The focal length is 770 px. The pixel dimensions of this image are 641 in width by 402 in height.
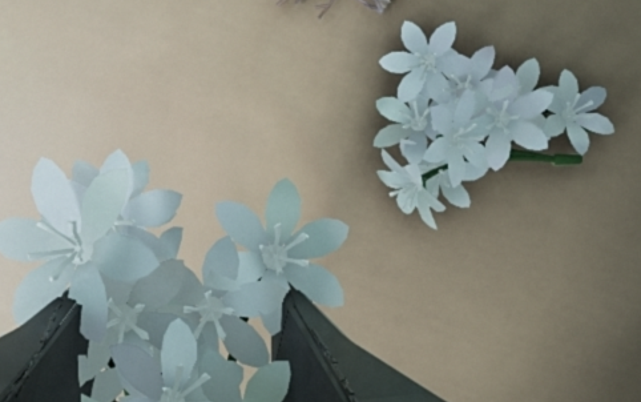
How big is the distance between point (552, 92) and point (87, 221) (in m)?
0.172

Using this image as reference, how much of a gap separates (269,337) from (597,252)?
119 millimetres

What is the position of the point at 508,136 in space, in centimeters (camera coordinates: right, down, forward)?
(5.6, -2.0, 25.0)

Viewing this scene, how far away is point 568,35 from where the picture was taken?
0.276 metres

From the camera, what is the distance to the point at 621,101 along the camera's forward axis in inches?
11.11

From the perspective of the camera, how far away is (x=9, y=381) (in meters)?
0.085

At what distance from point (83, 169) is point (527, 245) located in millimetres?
184

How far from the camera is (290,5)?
26.1 centimetres

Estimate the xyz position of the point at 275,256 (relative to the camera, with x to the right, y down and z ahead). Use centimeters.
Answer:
(-0.8, 1.0, 14.2)

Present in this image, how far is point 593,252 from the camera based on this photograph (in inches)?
11.37

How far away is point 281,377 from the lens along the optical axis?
0.125 m

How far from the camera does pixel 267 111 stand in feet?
0.869

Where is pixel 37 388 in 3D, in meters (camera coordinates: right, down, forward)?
(-0.036, 0.024, 0.094)

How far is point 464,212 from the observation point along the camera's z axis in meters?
0.280

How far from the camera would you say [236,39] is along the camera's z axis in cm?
26.0

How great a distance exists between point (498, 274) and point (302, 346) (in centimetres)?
18.1
